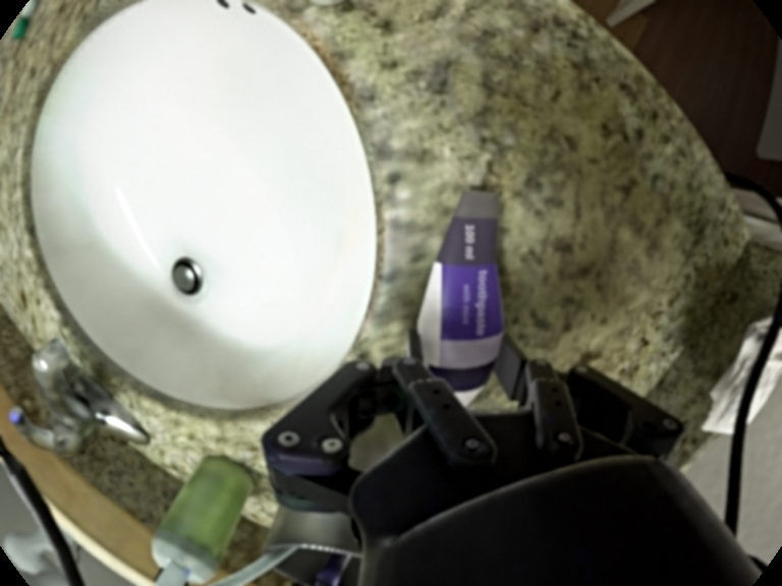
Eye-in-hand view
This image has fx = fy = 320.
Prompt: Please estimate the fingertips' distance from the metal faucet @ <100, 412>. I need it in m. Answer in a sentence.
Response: The distance from the fingertips to the metal faucet @ <100, 412> is 0.357 meters.

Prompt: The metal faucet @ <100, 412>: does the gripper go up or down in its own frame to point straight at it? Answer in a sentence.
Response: For pointing at the metal faucet @ <100, 412>, the required vertical shift in gripper coordinates is down.

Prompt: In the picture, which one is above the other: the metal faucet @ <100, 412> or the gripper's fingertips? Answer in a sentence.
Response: In the picture, the gripper's fingertips are above the metal faucet @ <100, 412>.

